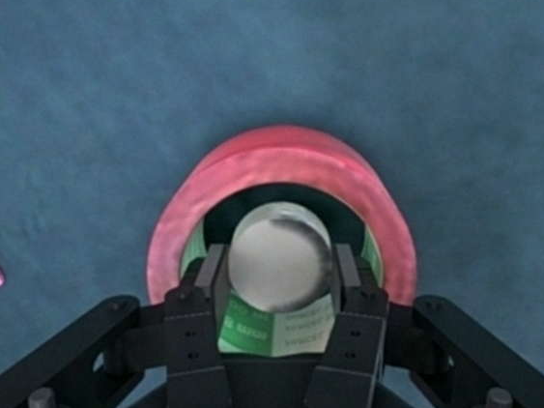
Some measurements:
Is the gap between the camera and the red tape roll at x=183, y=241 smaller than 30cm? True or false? true
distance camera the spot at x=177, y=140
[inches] approximately 8.9in
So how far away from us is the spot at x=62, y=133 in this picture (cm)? approximately 22.7cm
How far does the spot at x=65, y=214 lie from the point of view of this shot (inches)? approximately 9.4in
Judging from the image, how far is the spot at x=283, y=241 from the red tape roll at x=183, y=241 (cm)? approximately 3.7cm
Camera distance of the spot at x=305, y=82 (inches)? approximately 8.5in
